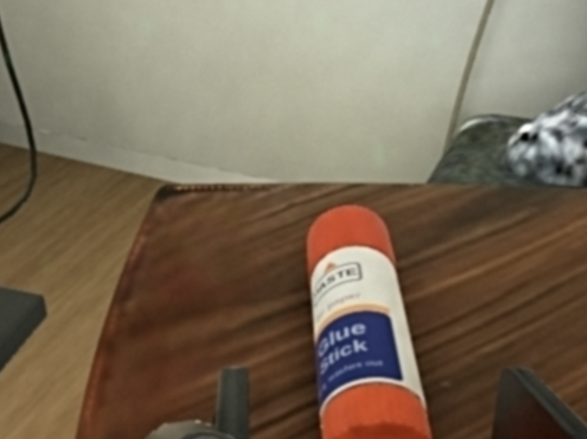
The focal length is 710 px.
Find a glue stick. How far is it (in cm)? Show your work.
Location: (369, 384)
Edge pixels: (317, 378), (415, 360)
Span in pixels = √((415 − 317)² + (378 − 360)²) = 100 px
Actual span ≈ 2.6 cm
Depth = focal length × actual span / span in pixels = 710 × 2.6 / 100 = 18.5 cm
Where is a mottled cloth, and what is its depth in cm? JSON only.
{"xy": [565, 154], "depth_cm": 136.7}
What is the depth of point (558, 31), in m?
1.72
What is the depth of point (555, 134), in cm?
138.4
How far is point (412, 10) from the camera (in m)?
1.84
